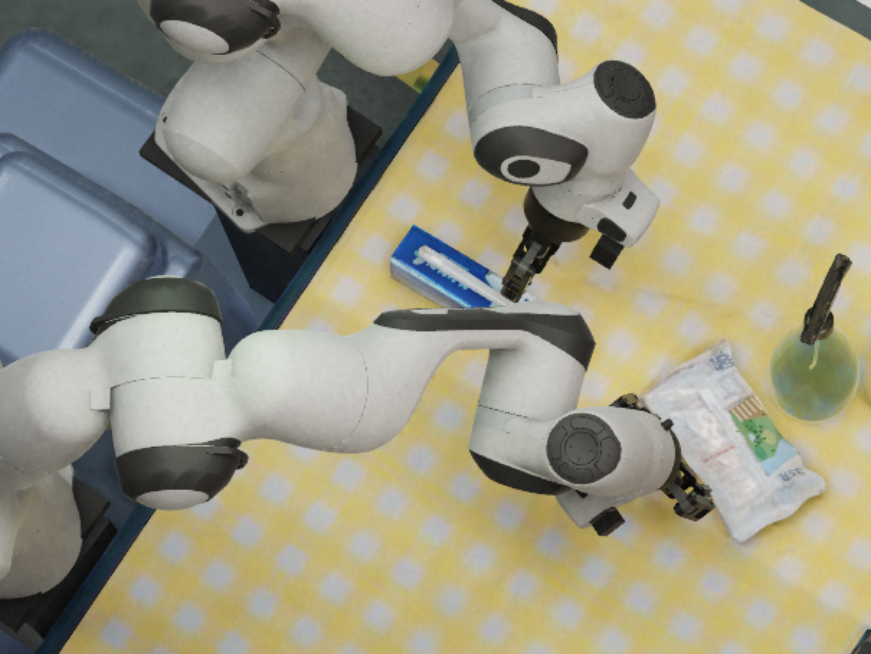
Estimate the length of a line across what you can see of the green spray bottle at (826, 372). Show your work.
Physical span ~ 9.5 cm
Opposite edges: (768, 372), (859, 372)
Span in pixels = 859 - 768 = 91 px
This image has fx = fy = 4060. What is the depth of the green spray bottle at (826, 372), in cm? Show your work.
Depth = focal length * physical span / span in pixels = 4060 * 9.5 / 91 = 423.8 cm
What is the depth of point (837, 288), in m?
4.065
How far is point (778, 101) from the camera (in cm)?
441.6
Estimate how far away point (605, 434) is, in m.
3.895
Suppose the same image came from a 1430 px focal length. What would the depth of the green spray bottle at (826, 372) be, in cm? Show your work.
Depth = focal length * physical span / span in pixels = 1430 * 9.5 / 91 = 149.3 cm
